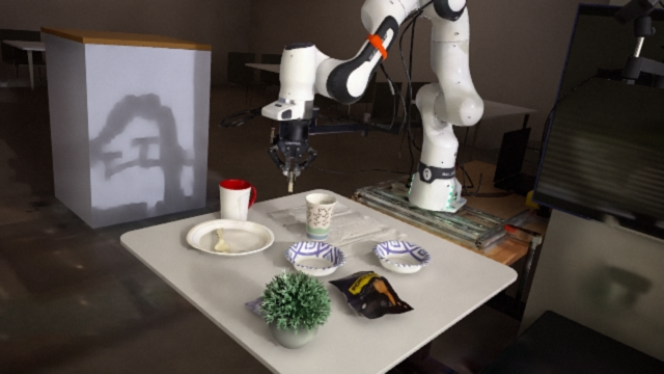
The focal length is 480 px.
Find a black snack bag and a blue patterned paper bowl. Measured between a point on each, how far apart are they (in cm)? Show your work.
Black snack bag: at (374, 289), depth ≈ 101.6 cm
Blue patterned paper bowl: at (312, 258), depth ≈ 122.4 cm
Difference in the image plane ≈ 14.2 cm
Depth difference = 122.4 − 101.6 = 20.8 cm
Total distance = √(difference in the image plane² + depth difference²) = √(14.2² + 20.8²) = 25.2 cm
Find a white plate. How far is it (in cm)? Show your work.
Position in the image: (204, 238)
Opposite edges: (185, 237), (273, 237)
Size in the image = 273 − 185 = 88 px
Actual size ≈ 22.2 cm
Distance = focal length × actual size / size in the image = 480 × 22.2 / 88 = 121.1 cm
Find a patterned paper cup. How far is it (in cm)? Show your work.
Position in the image: (323, 213)
Opposite edges: (321, 193), (321, 240)
Size in the image = 240 − 193 = 47 px
Actual size ≈ 13.3 cm
Distance = focal length × actual size / size in the image = 480 × 13.3 / 47 = 135.8 cm
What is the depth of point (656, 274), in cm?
139.0
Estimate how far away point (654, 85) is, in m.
1.162
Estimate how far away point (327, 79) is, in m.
1.153
